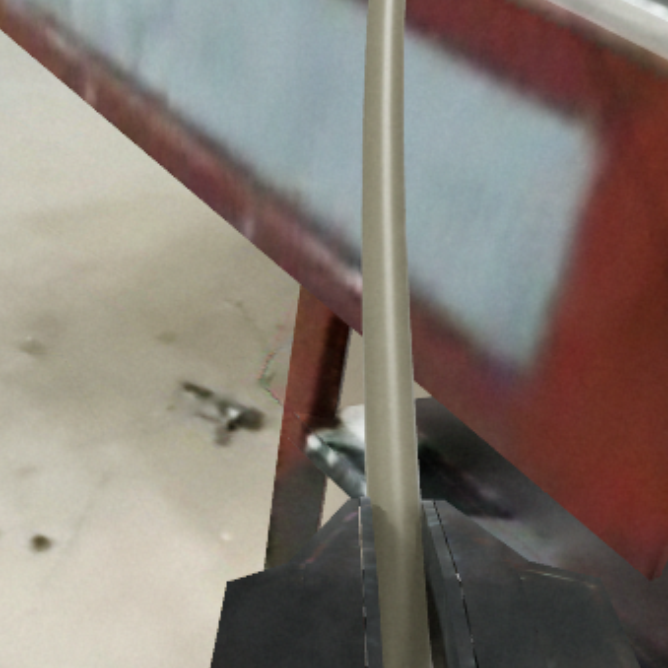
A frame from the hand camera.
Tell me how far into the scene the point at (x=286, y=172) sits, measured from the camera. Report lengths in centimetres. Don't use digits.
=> forty-two centimetres
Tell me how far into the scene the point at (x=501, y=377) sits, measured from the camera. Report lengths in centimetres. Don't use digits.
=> thirty-six centimetres
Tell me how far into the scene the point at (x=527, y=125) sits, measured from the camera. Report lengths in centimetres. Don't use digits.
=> thirty-three centimetres
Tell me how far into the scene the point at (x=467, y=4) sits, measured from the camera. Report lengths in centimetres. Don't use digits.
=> thirty-four centimetres
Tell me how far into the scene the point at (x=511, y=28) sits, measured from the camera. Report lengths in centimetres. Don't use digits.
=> thirty-three centimetres
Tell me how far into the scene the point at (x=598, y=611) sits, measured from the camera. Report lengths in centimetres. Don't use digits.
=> nine centimetres
